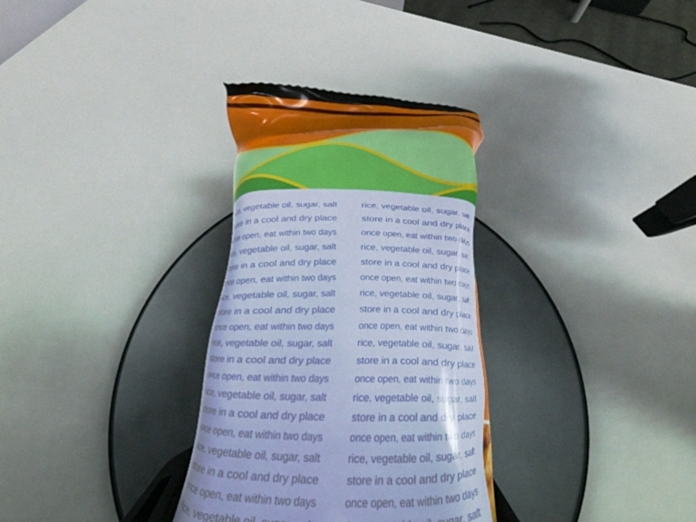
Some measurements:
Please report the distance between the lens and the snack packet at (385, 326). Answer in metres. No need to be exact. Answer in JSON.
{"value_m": 0.09}
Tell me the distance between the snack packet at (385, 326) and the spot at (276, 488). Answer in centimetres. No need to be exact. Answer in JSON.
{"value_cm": 5}
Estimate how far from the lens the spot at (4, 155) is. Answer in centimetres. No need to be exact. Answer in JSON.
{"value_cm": 23}
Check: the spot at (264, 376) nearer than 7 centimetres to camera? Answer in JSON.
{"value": false}
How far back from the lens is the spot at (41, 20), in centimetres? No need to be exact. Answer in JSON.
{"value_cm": 30}
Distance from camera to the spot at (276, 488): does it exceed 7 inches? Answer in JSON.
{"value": false}
